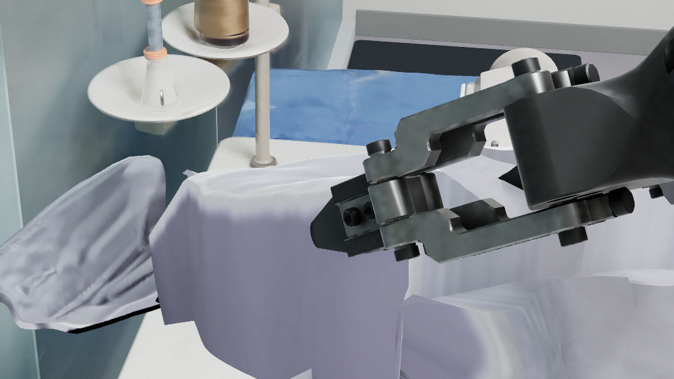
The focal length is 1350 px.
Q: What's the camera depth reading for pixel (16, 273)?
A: 0.61 m
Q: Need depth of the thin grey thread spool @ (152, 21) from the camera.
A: 1.16 m
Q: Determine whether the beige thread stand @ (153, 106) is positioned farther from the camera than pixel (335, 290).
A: yes
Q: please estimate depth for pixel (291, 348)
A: 0.43 m
